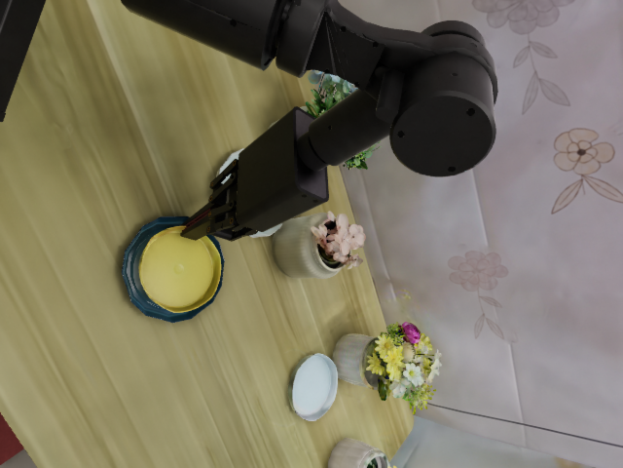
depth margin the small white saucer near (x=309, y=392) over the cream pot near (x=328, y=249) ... 107mm
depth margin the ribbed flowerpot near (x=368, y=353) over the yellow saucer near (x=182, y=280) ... 191mm
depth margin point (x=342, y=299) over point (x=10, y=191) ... 347mm
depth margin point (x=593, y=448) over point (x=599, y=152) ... 164mm
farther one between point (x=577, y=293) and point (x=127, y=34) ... point (x=577, y=293)
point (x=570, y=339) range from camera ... 645mm
